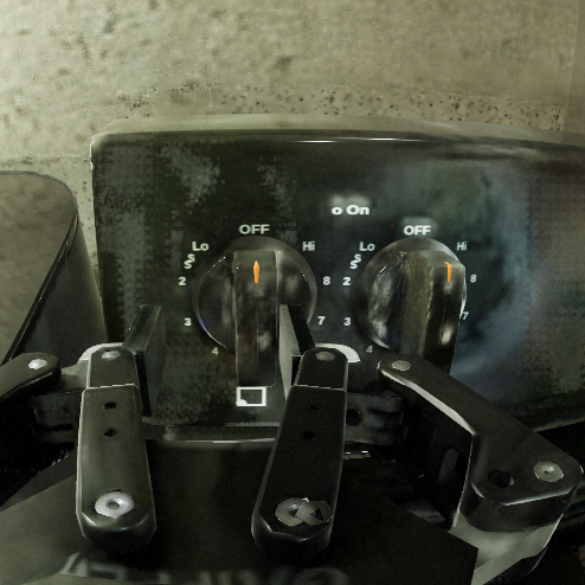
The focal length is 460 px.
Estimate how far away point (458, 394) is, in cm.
9.0
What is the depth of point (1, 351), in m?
0.142
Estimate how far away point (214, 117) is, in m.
0.211
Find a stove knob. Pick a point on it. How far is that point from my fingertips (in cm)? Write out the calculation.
Where the fingertips would meet: at (221, 330), depth ≈ 15.9 cm
Stove knob: at (249, 330), depth ≈ 16.5 cm
Forward = object depth − fingertip depth = 16.5 − 15.9 = 0.6 cm
Right of the fingertips ≈ 1.0 cm
Down from the fingertips ≈ 0.1 cm
Distance = √(forward² + right² + down²) = √(0.6² + 1.0² + 0.1²) = 1.2 cm
